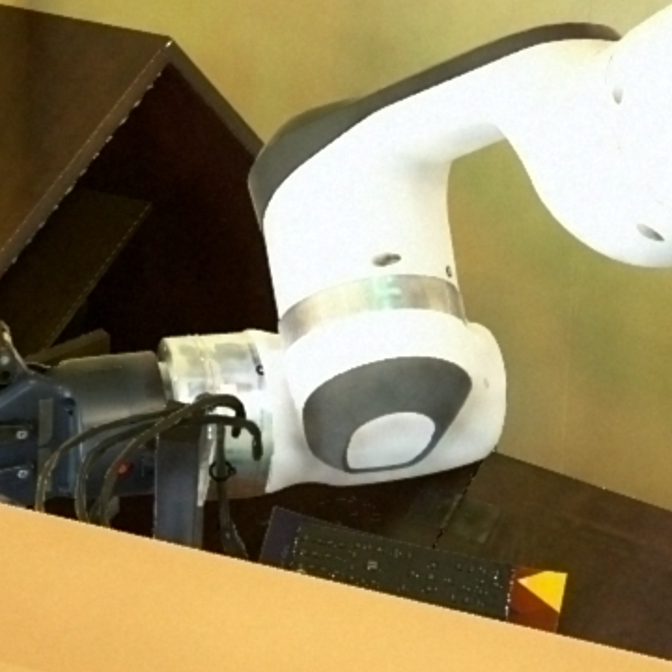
What's the camera's distance to the spot at (x=62, y=43)?
(1) 2.75 m
(2) 4.03 m
-> 1
whats closer to the camera the spot at (x=635, y=490) or the spot at (x=247, y=256)
(1) the spot at (x=247, y=256)
(2) the spot at (x=635, y=490)
-> 1
depth of the spot at (x=667, y=639)
(1) 0.69 m
(2) 1.36 m
(3) 2.69 m
-> 3
depth of the spot at (x=478, y=568)
(1) 1.37 m
(2) 2.63 m
-> 2
Tell me if the spot at (x=236, y=161) is farther away than the spot at (x=488, y=628).
(1) No
(2) Yes
-> 2
Now find how far the spot at (x=488, y=628) is from the spot at (x=236, y=161).
(1) 1.17 m
(2) 1.81 m
(3) 2.81 m
-> 2
